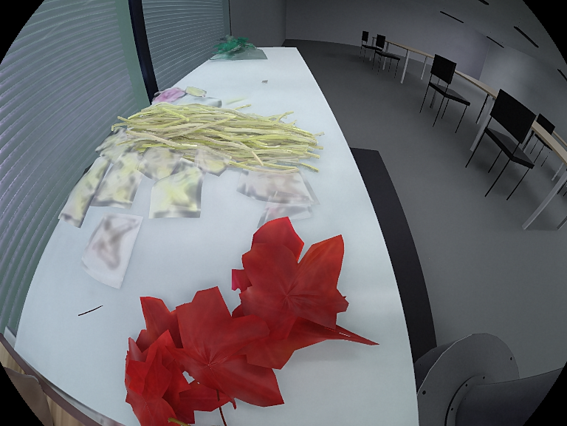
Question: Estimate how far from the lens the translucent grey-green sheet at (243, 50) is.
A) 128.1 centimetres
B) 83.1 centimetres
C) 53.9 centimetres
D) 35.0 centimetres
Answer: B

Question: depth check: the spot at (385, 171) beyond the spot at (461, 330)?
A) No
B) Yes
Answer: B

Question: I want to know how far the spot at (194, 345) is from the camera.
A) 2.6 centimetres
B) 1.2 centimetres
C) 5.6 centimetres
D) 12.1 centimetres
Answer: D

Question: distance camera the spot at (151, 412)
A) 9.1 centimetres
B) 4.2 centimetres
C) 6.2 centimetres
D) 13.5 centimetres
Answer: A

